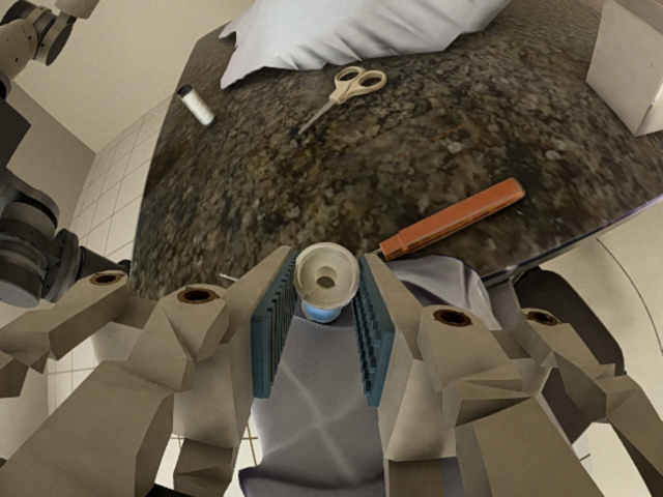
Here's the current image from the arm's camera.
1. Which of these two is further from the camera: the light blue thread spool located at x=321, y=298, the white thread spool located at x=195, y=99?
white thread spool
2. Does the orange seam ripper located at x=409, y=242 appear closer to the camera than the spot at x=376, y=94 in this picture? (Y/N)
Y
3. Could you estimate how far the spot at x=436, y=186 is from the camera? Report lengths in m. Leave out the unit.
0.185
